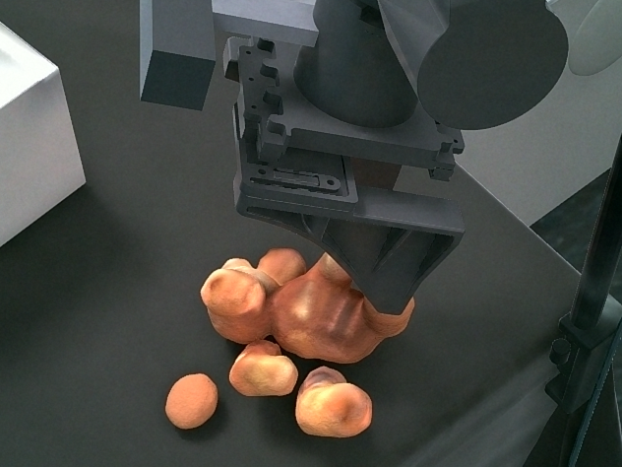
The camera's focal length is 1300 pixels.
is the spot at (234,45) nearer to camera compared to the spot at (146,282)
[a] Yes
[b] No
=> a
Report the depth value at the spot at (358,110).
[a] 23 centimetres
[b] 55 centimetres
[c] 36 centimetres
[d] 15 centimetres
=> b
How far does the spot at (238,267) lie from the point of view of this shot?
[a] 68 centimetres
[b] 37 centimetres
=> a
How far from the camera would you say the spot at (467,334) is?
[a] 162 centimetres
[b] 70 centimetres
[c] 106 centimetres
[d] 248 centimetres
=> b
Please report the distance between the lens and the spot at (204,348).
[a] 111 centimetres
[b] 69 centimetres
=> b
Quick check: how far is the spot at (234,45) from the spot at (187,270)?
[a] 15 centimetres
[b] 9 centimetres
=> a
